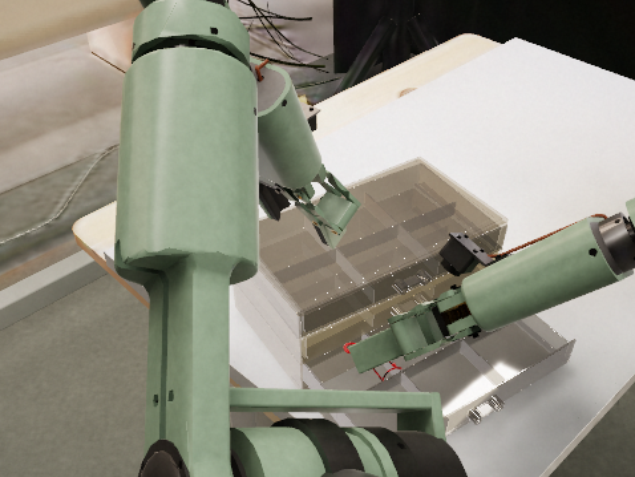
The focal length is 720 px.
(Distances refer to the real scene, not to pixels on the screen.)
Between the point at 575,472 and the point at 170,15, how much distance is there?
4.079 ft

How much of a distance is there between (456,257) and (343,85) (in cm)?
160.8

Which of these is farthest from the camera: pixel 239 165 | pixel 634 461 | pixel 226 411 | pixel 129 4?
pixel 129 4

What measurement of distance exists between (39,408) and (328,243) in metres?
1.025

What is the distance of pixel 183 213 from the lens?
0.945ft

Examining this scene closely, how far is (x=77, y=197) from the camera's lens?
6.474ft

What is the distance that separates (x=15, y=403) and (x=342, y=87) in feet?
3.923

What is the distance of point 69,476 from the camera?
1312 millimetres

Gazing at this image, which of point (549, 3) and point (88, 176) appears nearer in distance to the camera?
point (549, 3)

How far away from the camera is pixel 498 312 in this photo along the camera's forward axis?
47.2 cm

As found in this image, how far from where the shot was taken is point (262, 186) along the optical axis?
0.638 metres

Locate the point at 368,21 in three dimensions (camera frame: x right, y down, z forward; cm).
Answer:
(15.8, -67.0, 223.1)

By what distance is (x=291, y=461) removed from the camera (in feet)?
0.931

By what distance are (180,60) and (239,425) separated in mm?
785

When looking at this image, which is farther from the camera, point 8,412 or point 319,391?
point 8,412

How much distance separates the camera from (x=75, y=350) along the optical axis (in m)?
1.547

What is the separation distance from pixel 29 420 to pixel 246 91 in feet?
4.193

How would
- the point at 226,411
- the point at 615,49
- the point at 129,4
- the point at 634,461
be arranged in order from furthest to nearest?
the point at 129,4 > the point at 615,49 > the point at 634,461 > the point at 226,411

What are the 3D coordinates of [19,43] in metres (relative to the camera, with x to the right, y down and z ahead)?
(-0.801, -0.524, 1.937)

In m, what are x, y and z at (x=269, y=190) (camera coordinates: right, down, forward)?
(-0.044, -0.043, 0.650)

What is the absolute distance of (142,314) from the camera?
1628mm

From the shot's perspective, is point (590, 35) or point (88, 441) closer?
point (88, 441)

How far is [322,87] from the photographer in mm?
2452
